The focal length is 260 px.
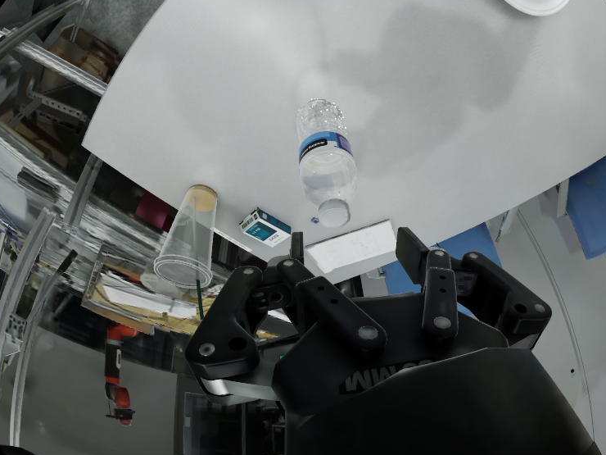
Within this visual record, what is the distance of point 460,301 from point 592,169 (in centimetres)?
129.4

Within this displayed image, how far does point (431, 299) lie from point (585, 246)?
1189mm

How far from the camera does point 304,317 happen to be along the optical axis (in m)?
0.099

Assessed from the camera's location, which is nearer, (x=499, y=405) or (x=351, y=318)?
(x=499, y=405)

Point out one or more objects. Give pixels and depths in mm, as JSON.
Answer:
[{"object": "white rectangular slab", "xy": [371, 246], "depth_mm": 628}, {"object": "clear water bottle", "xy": [324, 145], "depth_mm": 255}, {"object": "plastic cup", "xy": [200, 227], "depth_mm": 396}]

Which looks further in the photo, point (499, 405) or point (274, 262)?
point (274, 262)

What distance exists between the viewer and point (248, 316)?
4.68 inches

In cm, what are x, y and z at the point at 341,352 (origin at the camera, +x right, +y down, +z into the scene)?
(1.1, 3.8, 7.2)

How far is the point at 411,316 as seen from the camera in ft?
0.275

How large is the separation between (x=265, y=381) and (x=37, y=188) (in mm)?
654

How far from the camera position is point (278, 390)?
0.064m

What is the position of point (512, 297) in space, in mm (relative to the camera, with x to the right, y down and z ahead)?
(86, 29, 80)

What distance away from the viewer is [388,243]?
61.8 cm

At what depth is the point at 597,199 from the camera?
0.575 m

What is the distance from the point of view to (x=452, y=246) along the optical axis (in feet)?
2.781

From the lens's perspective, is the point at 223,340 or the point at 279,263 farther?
the point at 279,263

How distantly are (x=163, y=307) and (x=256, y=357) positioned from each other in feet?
2.595

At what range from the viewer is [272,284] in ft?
0.379
